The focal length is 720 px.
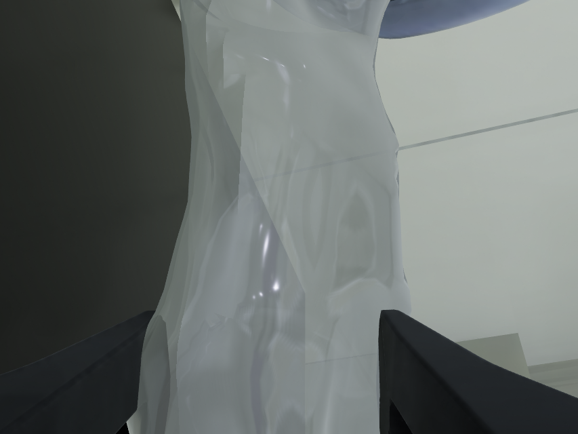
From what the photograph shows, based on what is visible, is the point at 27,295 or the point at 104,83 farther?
the point at 104,83

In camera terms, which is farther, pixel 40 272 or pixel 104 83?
pixel 104 83

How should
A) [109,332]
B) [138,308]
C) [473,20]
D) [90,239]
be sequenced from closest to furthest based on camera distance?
[109,332] < [473,20] < [90,239] < [138,308]

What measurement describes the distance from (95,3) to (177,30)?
109 mm

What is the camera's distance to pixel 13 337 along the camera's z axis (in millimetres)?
227

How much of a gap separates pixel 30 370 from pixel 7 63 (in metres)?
0.209

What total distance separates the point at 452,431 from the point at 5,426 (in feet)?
0.120

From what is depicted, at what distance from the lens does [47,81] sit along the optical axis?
27.9cm

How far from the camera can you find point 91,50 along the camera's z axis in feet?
1.055

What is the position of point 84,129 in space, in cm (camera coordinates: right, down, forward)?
(-8.5, -3.6, 30.0)

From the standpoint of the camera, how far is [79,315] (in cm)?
26.8

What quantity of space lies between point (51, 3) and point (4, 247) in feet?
0.376

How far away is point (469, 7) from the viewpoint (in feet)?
0.507

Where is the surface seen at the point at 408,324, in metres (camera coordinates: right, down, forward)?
(0.016, 0.014, 0.093)

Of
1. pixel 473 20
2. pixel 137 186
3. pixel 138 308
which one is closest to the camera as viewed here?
pixel 473 20

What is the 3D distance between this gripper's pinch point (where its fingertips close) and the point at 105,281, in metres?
0.196

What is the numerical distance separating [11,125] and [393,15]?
144 mm

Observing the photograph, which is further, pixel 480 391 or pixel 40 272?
pixel 40 272

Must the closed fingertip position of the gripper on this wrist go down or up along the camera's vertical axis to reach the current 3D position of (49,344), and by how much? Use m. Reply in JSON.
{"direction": "down", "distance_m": 0.023}

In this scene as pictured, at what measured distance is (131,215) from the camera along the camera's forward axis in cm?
32.7

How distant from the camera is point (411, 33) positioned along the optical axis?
0.175m

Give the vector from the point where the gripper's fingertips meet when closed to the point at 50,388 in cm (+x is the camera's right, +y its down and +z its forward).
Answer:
(-1.9, -0.4, -4.5)

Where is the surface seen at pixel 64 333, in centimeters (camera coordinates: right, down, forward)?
(-7.9, 4.1, 25.5)

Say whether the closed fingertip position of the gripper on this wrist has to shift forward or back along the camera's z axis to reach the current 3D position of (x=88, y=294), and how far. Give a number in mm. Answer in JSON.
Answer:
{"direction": "forward", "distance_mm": 167}

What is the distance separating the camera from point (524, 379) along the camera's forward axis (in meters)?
0.067

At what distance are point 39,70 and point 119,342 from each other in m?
0.217

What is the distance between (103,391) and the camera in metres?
0.076
